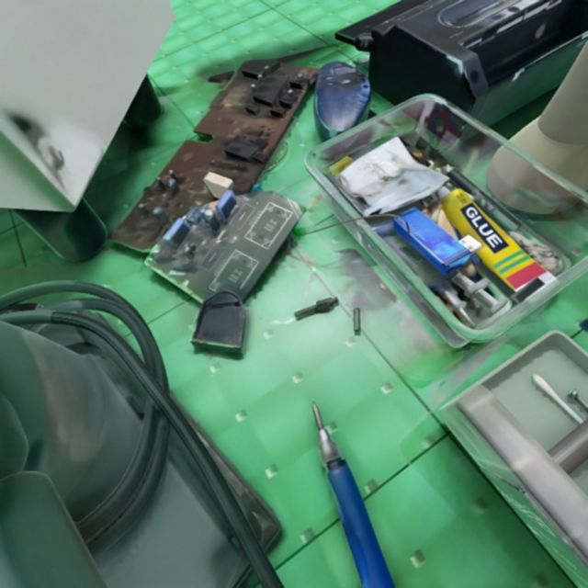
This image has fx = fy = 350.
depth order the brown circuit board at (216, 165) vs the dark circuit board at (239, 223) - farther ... The brown circuit board.
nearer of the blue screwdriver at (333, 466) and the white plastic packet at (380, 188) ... The blue screwdriver.
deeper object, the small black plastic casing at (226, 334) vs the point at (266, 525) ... The small black plastic casing at (226, 334).
